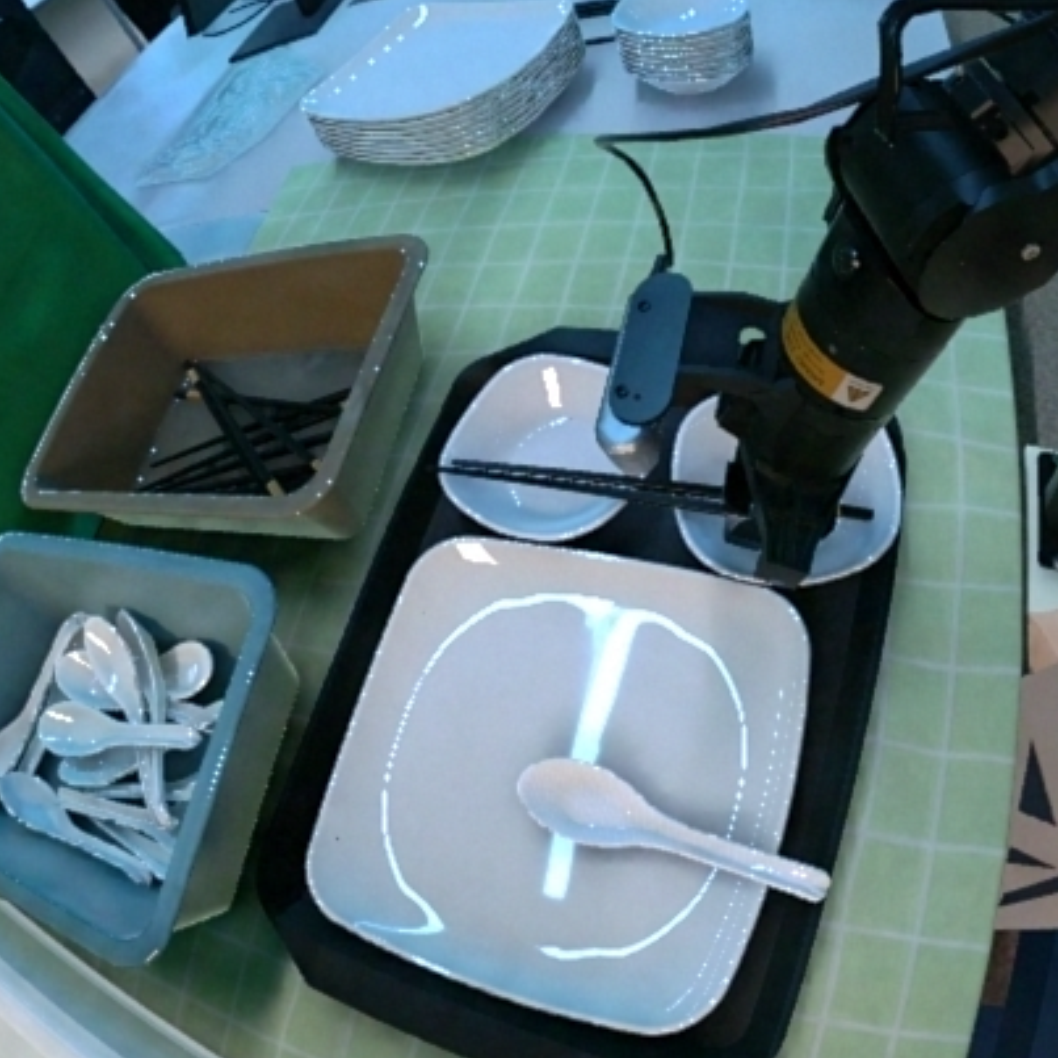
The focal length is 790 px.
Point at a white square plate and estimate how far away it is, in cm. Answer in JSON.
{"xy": [723, 762], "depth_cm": 38.5}
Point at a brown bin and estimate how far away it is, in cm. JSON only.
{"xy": [219, 324], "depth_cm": 59.9}
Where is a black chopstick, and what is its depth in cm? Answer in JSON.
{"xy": [649, 500], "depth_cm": 42.2}
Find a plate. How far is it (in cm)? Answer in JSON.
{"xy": [486, 48], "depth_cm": 65.1}
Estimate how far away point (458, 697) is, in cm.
44.0
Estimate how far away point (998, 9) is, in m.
0.129
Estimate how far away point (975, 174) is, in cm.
16.4
